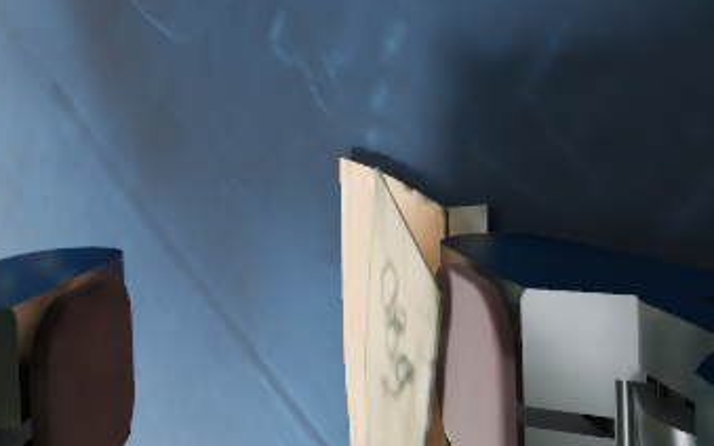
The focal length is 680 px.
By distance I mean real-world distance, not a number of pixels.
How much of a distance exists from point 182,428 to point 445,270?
0.160 metres

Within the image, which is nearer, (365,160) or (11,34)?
(365,160)

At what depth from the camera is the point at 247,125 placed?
186 millimetres

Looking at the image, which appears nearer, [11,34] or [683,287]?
[683,287]

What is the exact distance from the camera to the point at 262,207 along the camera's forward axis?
0.188m

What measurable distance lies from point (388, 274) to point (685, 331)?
6.8 cm

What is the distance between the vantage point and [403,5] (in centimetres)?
14.2

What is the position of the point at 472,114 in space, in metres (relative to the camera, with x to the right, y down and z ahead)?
(0.023, -0.022, 0.137)

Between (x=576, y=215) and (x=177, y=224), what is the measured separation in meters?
0.134

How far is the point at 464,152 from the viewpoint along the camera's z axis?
140 mm

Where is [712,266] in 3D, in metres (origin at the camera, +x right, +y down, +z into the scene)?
(0.056, 0.006, 0.114)

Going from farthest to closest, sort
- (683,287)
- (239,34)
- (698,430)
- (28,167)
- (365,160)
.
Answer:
(28,167) > (239,34) > (365,160) > (683,287) > (698,430)

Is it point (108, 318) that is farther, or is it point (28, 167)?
point (28, 167)

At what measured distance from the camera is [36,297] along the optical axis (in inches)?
3.58

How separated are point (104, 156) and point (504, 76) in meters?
0.167

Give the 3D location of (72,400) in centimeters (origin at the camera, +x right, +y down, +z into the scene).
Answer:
(-4.0, 2.5, 9.7)

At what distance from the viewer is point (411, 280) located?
12.1 cm

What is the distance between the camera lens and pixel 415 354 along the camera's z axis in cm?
12.3

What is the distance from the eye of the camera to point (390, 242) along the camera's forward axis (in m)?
0.130

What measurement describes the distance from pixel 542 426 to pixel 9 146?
0.951ft

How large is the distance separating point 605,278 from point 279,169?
4.06 inches

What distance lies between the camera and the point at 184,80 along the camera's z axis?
0.663ft

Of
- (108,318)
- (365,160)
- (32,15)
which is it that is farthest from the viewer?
(32,15)
